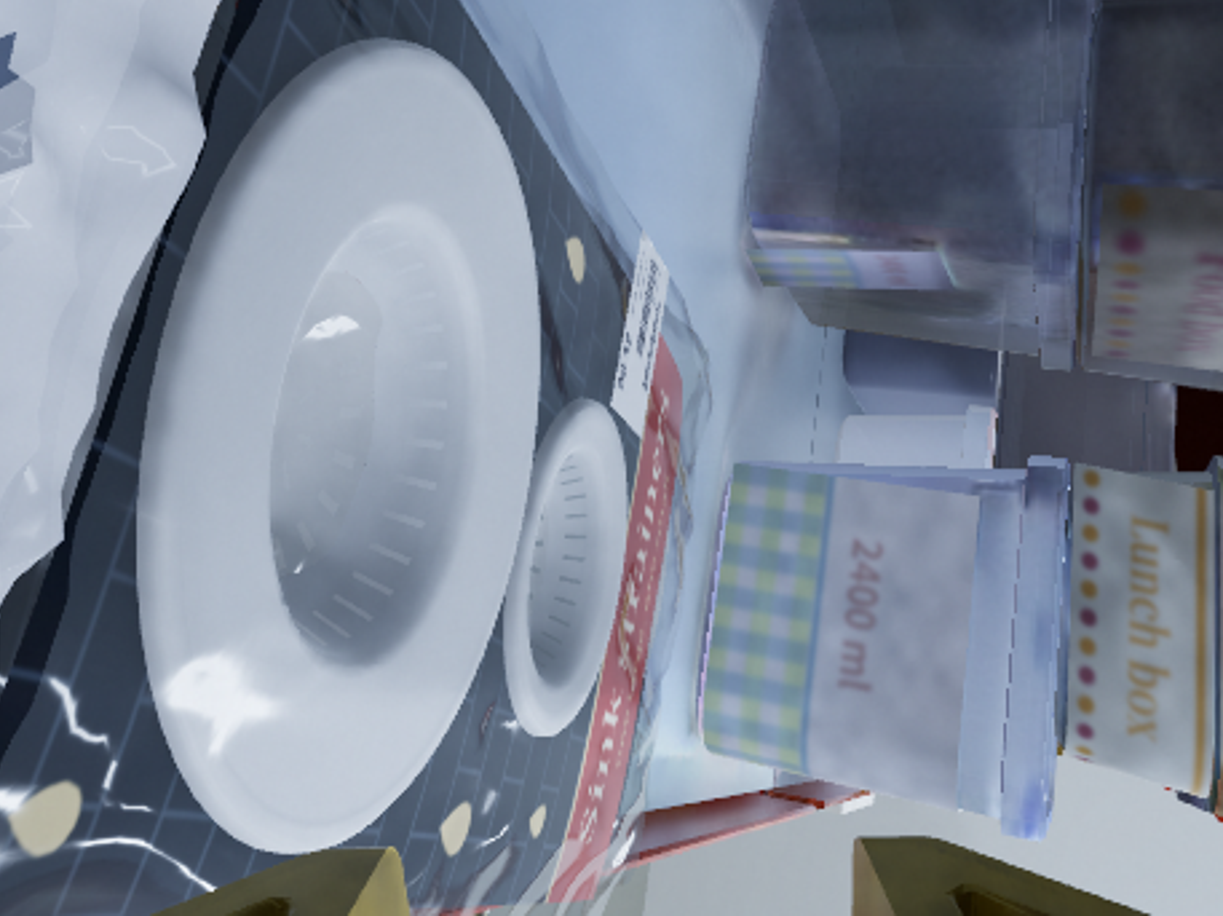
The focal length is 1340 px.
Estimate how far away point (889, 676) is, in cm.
50.5
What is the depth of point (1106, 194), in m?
0.508
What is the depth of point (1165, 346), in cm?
58.8
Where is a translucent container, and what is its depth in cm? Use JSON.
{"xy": [940, 622], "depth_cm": 50.4}
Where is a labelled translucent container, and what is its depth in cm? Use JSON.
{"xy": [1170, 582], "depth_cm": 49.6}
